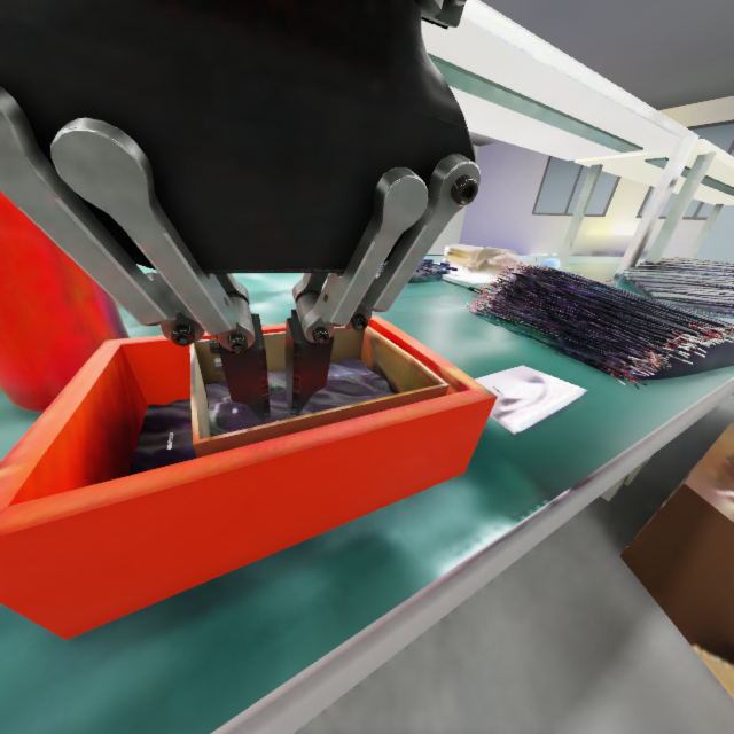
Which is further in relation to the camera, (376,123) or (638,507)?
(638,507)

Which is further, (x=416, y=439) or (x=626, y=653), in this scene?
(x=626, y=653)

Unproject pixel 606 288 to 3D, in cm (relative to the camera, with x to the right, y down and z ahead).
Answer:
(34.3, -11.3, 40.4)

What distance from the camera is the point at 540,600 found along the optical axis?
0.758 m

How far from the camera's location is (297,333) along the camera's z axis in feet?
0.325

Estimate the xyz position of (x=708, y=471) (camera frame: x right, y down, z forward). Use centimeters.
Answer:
(92.6, 28.5, 76.5)

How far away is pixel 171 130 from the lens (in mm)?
45

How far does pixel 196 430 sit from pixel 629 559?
4.121 ft

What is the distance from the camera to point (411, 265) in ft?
0.244

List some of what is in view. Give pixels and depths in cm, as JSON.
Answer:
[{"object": "white paper sheet", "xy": [520, 414], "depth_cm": 21.9}]

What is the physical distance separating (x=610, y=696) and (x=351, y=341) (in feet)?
3.247

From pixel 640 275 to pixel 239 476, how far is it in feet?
3.434

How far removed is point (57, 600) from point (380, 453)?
0.107m

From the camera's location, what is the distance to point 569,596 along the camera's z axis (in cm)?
77.0

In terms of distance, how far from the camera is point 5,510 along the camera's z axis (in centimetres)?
7.2

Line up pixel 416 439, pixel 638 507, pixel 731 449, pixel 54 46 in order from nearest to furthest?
1. pixel 54 46
2. pixel 416 439
3. pixel 731 449
4. pixel 638 507

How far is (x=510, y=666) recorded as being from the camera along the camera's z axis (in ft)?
2.094

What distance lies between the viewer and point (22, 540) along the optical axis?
0.069m
